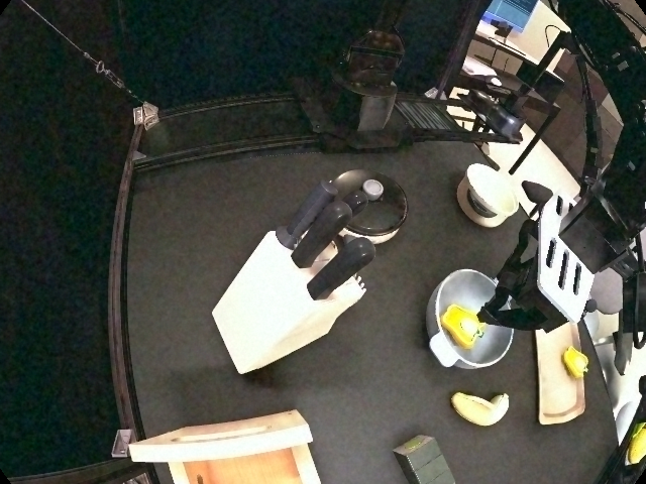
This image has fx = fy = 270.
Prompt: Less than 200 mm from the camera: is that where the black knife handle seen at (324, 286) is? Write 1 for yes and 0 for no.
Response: 1

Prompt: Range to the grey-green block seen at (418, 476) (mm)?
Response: 187

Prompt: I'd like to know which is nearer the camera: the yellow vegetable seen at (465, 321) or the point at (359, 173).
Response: yellow vegetable seen at (465, 321)

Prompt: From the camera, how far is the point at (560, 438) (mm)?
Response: 229

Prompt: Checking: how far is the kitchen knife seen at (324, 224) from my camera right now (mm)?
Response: 173

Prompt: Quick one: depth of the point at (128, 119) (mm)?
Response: 398

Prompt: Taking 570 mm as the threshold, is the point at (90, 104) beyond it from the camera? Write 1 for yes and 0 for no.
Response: 0

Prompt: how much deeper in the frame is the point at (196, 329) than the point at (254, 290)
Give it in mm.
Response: 64

